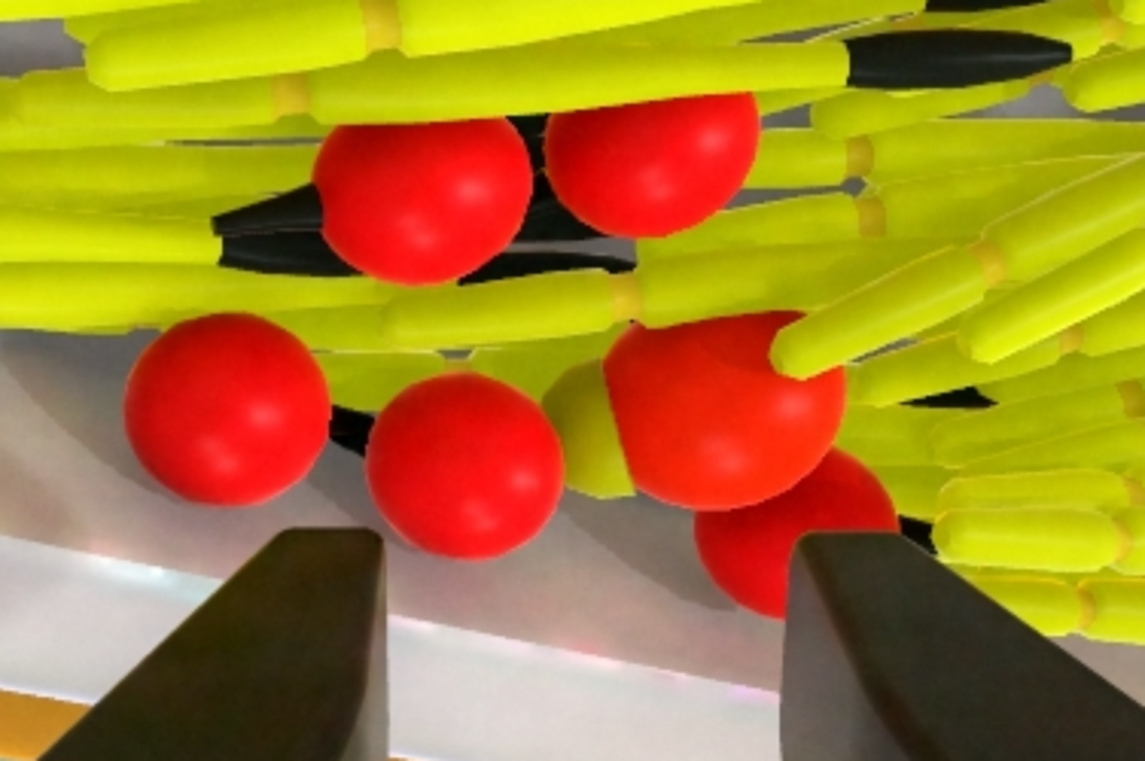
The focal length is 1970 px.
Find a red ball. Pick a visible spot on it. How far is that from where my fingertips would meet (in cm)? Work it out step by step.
Where the fingertips would meet: pixel (584, 649), depth ≈ 8.0 cm
Red ball: pixel (239, 430), depth ≈ 10.9 cm
Forward = object depth - fingertip depth = 10.9 - 8.0 = 2.9 cm
Right of the fingertips ≈ -1.7 cm
Down from the fingertips ≈ -0.4 cm
Distance = √(forward² + right² + down²) = √(2.9² + (-1.7)² + (-0.4)²) = 3.4 cm
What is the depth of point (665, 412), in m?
0.12
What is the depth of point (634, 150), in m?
0.11
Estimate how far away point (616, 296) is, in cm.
11.8
